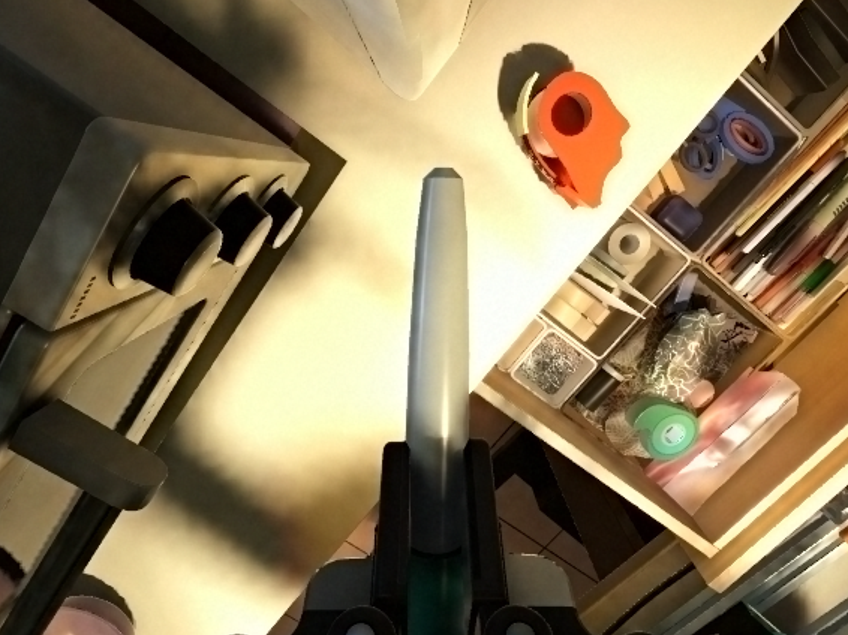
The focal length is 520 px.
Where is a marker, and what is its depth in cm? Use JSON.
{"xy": [442, 268], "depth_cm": 10.7}
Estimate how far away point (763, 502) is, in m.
0.552
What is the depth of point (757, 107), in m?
0.524
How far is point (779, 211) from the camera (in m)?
0.549
